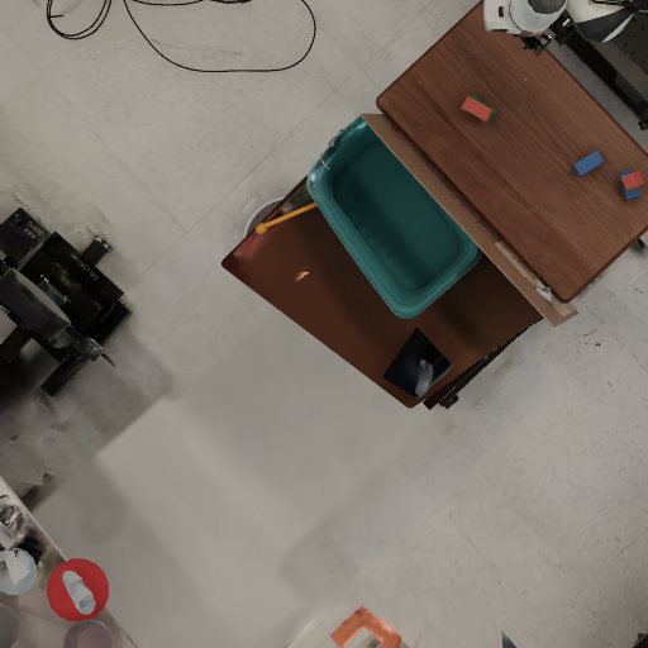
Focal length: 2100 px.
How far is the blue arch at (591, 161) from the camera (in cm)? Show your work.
True size ≈ 6.1 cm
Endpoints: (576, 171), (600, 156)
Apparent size = √((600 - 576)² + (171 - 156)²) = 28 px
Distance = focal length × true size / apparent size = 2100 × 6.1 / 28 = 457.5 cm
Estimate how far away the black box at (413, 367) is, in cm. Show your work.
True size ≈ 11.7 cm
Endpoints: (396, 385), (435, 346)
Apparent size = √((435 - 396)² + (385 - 346)²) = 55 px
Distance = focal length × true size / apparent size = 2100 × 11.7 / 55 = 446.7 cm
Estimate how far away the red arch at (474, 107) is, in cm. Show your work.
True size ≈ 6.1 cm
Endpoints: (464, 102), (489, 116)
Apparent size = √((489 - 464)² + (116 - 102)²) = 29 px
Distance = focal length × true size / apparent size = 2100 × 6.1 / 29 = 441.7 cm
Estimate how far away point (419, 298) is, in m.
4.547
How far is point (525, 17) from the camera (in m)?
3.893
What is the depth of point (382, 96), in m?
4.523
